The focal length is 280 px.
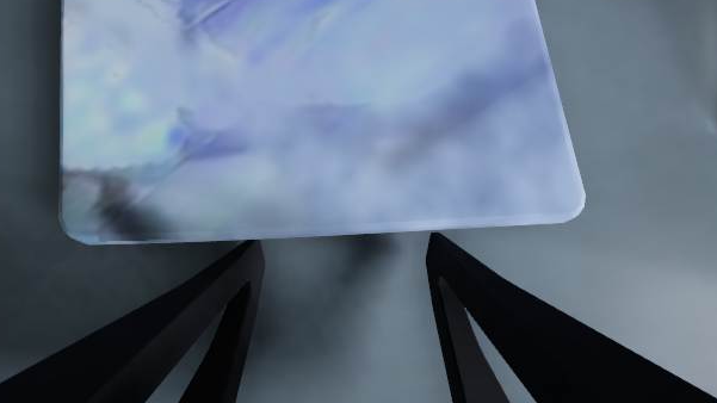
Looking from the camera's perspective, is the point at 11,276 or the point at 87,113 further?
the point at 11,276

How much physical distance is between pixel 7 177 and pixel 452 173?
173mm

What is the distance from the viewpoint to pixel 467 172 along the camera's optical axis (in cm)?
7.7

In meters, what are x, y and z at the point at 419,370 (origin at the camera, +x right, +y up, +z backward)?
(0.022, -0.062, -0.106)

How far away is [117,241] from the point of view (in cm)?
7.5

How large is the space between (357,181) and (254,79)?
4.1 cm

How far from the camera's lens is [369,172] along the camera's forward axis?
76 mm

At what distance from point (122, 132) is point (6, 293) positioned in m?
0.094

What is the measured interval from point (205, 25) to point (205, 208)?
5.3cm

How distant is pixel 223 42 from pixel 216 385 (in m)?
0.095

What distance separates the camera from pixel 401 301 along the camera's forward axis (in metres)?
0.109

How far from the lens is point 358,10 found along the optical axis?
8.0cm

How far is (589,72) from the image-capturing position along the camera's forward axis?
125 mm

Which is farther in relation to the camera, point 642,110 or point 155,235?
point 642,110

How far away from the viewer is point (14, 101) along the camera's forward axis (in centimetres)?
11.7

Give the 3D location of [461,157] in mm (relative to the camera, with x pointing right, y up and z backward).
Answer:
(28, 12, -77)

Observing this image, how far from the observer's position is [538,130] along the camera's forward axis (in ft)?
0.257

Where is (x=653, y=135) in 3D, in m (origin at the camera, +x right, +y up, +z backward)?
(0.124, 0.028, -0.121)

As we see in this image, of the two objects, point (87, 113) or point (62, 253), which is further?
point (62, 253)

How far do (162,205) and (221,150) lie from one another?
0.070 feet

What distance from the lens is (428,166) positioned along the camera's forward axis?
3.02 inches
